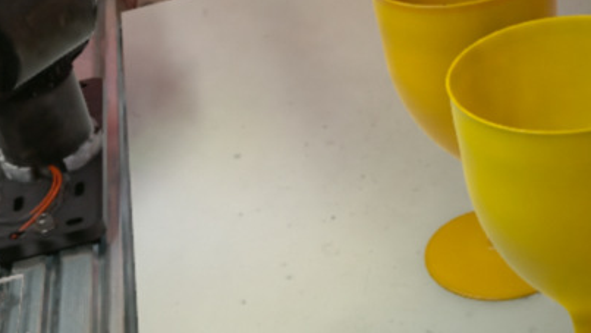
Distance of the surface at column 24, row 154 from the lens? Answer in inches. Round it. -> 27 inches
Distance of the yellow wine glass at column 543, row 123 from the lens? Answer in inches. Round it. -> 18 inches
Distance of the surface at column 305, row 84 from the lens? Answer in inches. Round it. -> 30 inches
